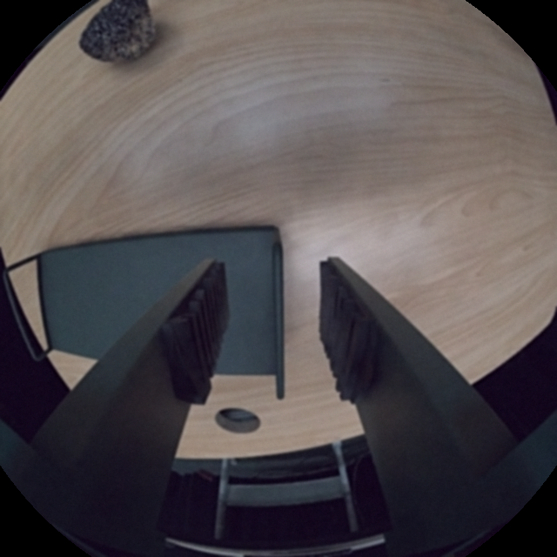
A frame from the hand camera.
Query: distance from camera to the point at x=121, y=308? Tell me briefly.
Result: Around 0.140 m.
Query: How far is the point at x=266, y=160 from where the picture was taken? Tell me briefly.
Result: Around 0.135 m.
Query: Given the point at x=477, y=246 and the point at x=438, y=103, return the one closer to the camera. Tell me briefly.
Result: It looks like the point at x=438, y=103 is nearer.
Query: Is the gap between the camera and the point at x=513, y=374 smaller than 0.5 m? Write 1 for yes and 0 for no.
Result: 0
Query: camera to the point at x=185, y=61 distance pls
Tell me briefly.
Result: Depth: 0.105 m.
